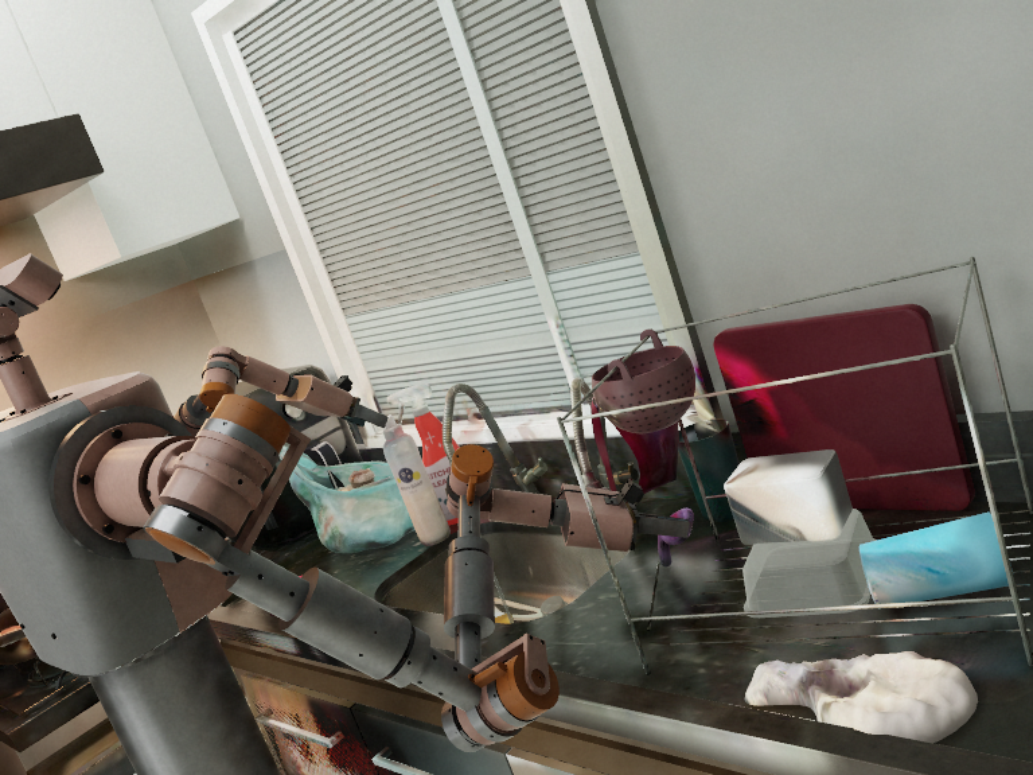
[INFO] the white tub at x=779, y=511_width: 0.5 feet
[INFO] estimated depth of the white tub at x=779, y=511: 4.0 feet
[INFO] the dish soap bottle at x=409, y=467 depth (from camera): 5.9 feet
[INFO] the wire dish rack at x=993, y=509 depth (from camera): 3.0 feet
